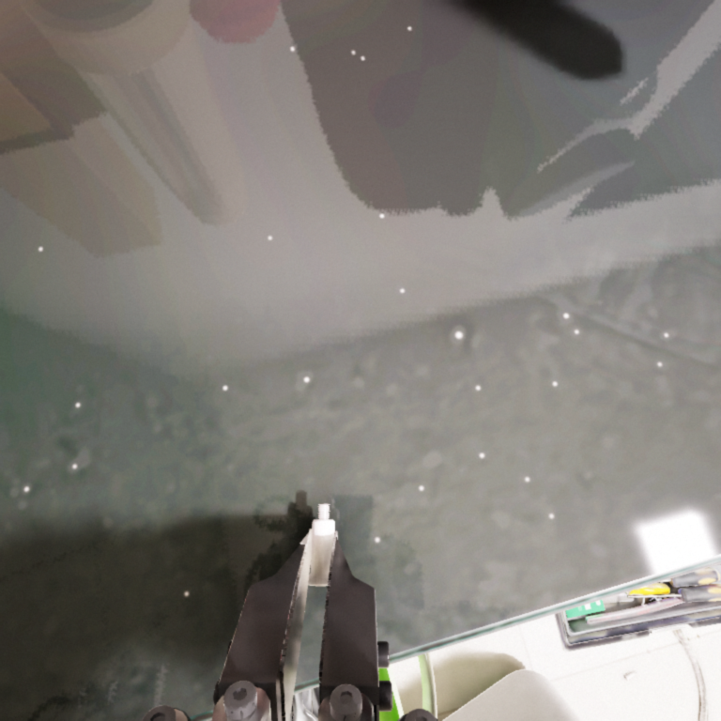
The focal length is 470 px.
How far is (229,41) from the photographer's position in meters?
0.199

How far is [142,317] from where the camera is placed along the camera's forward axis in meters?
0.175

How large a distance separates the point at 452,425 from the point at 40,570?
150 mm

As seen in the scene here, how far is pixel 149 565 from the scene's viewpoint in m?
0.159

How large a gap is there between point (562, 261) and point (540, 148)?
0.049 meters

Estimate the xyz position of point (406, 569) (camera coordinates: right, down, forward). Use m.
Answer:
(0.015, 0.071, 0.158)

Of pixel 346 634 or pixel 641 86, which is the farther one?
pixel 641 86

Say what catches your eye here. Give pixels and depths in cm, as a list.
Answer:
- black toolbox (632, 630): 80.6 cm

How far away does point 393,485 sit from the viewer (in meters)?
0.163

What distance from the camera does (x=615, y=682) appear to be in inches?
35.77

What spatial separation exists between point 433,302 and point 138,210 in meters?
0.121

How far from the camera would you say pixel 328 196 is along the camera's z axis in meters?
0.185

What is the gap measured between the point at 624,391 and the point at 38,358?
21.6cm

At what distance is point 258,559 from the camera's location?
159 mm

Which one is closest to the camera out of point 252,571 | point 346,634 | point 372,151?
point 346,634

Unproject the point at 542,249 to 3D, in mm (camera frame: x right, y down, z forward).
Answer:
(70, -43, 180)

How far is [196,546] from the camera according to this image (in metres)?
0.160

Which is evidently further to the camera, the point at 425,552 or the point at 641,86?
the point at 641,86
